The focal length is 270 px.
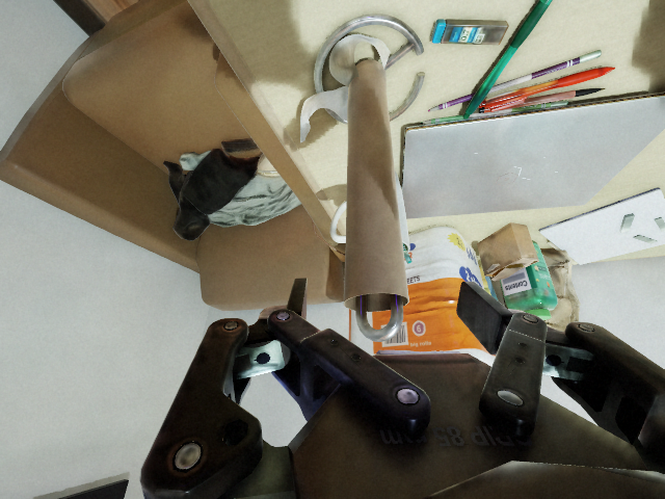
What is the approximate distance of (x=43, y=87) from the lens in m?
0.764

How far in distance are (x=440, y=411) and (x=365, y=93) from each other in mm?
299

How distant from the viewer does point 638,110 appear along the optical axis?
1.141 feet

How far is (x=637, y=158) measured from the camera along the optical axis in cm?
44.6

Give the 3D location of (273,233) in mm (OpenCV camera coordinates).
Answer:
(-217, -59, 1006)

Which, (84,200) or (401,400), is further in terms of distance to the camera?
(84,200)

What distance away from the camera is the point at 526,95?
34.4cm

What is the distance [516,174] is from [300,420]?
90.4 cm

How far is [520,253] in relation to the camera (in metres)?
0.585

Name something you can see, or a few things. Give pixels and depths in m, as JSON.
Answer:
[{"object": "white rectangular slab", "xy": [582, 234], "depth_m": 0.642}, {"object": "dark cloth", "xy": [191, 192], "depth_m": 0.888}, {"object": "red pen", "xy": [588, 75], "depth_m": 0.322}, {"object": "brown cardboard tube", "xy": [367, 136], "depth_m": 0.257}, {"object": "silver laptop", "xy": [507, 175], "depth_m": 0.457}, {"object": "small brown carton", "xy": [501, 247], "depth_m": 0.634}]

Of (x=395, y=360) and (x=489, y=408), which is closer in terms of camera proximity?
(x=489, y=408)

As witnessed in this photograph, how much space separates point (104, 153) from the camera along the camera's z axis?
80.8 cm

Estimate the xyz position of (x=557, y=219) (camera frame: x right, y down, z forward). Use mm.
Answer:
(502, -66, 608)

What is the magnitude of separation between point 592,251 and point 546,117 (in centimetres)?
56.2

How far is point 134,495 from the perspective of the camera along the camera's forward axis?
841 millimetres

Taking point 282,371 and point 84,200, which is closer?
point 282,371

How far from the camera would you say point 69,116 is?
733mm

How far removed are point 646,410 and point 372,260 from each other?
136mm
